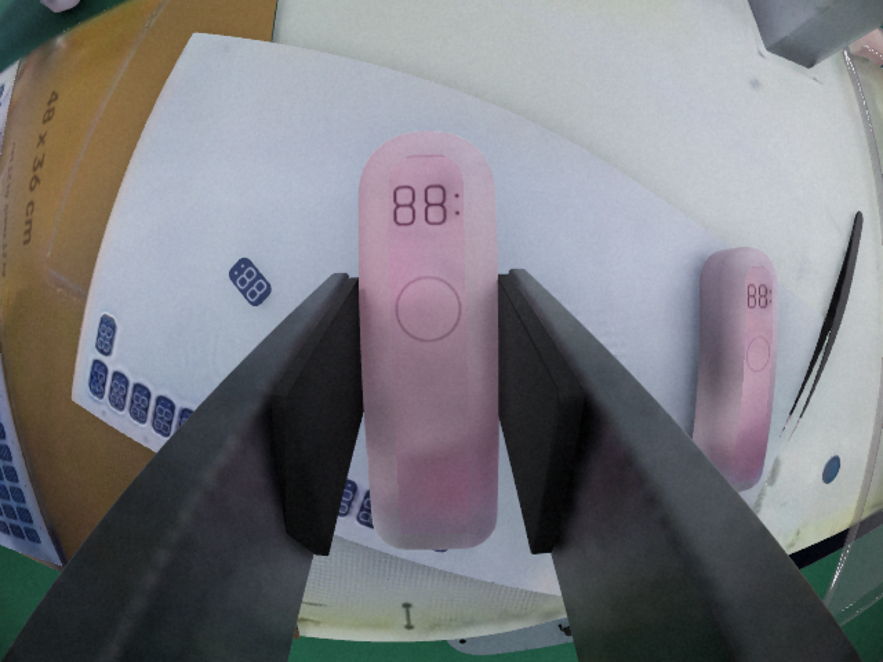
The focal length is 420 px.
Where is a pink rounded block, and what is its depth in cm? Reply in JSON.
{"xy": [417, 469], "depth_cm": 8.6}
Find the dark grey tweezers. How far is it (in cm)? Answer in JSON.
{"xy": [838, 298], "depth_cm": 14.6}
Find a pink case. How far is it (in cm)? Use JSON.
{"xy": [725, 284], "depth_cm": 12.5}
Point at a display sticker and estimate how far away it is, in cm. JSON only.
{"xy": [242, 277], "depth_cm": 14.0}
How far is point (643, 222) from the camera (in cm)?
14.3
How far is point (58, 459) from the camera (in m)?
0.148
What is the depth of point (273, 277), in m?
0.141
